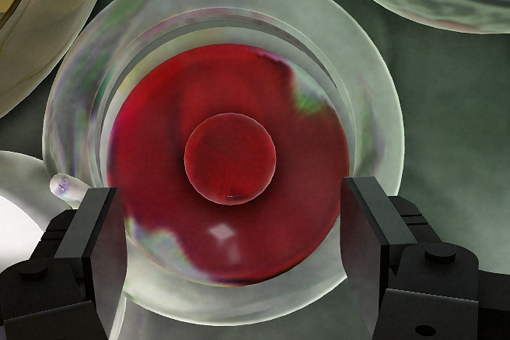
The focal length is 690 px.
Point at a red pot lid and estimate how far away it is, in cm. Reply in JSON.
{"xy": [255, 173], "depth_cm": 19.1}
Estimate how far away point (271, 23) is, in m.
0.219
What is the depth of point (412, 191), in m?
0.297
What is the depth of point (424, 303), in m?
0.091
